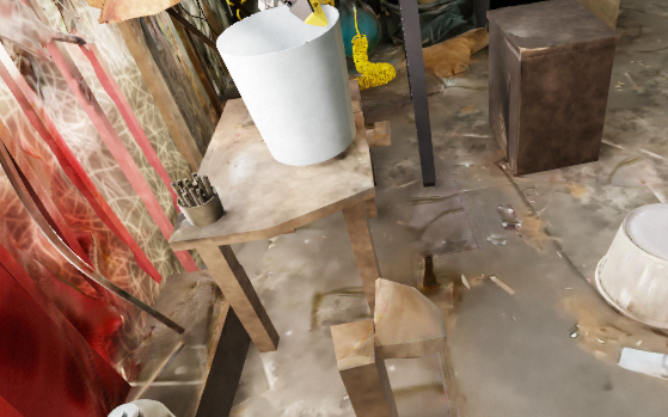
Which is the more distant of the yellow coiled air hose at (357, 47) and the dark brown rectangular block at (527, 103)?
yellow coiled air hose

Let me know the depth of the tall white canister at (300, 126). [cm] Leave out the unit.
92.4

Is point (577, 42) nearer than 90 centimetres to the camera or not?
No

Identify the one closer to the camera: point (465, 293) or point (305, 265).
point (465, 293)

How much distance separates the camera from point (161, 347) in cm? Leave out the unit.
107.0

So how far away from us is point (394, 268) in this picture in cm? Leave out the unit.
128.0

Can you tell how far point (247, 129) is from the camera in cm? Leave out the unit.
116.8

